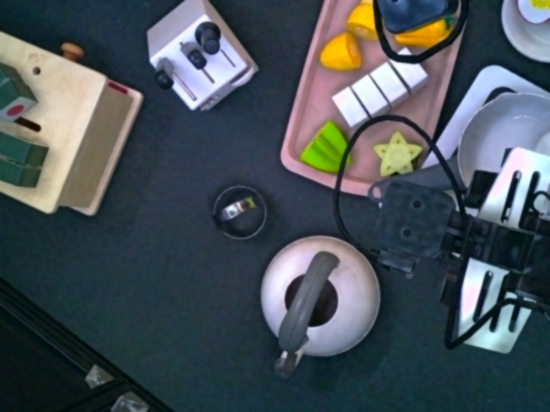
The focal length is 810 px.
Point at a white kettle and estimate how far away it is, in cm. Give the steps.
Position in the image: (333, 295)
Edge pixels: (309, 236), (331, 355)
Apparent size = sqrt((331 - 309)**2 + (355 - 236)**2) = 121 px
Real size ~ 12.2 cm
Distance from the camera = focal length * real size / apparent size = 810 * 12.2 / 121 = 81.7 cm
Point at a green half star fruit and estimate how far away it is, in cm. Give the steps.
Position in the image: (331, 155)
Edge pixels: (316, 168), (338, 130)
Apparent size = sqrt((338 - 316)**2 + (168 - 130)**2) = 44 px
Real size ~ 4.5 cm
Distance from the camera = focal length * real size / apparent size = 810 * 4.5 / 44 = 82.8 cm
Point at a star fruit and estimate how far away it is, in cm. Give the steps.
Position in the image: (391, 163)
Edge pixels: (379, 157), (420, 146)
Apparent size = sqrt((420 - 379)**2 + (157 - 146)**2) = 42 px
Real size ~ 4.2 cm
Distance from the camera = focal length * real size / apparent size = 810 * 4.2 / 42 = 81.0 cm
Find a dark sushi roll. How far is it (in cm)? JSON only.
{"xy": [16, 100], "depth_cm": 77.3}
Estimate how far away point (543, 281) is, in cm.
51.2
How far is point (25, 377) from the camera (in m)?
0.80
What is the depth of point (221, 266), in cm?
87.8
